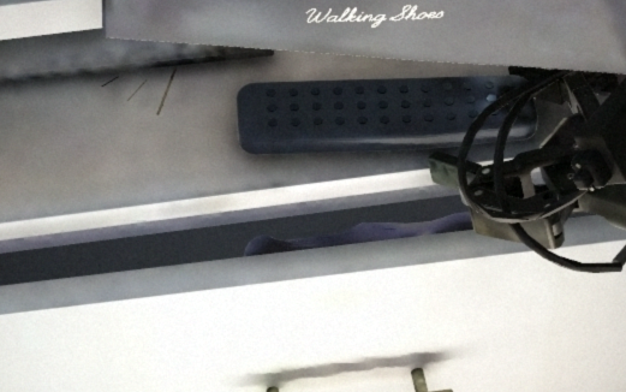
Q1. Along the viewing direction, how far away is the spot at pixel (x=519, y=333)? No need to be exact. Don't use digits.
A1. two hundred two centimetres

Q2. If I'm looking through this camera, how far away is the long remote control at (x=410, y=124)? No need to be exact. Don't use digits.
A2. one hundred ninety-three centimetres

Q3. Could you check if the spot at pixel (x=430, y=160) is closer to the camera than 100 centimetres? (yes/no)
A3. no

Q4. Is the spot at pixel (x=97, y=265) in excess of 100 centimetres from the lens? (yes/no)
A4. yes

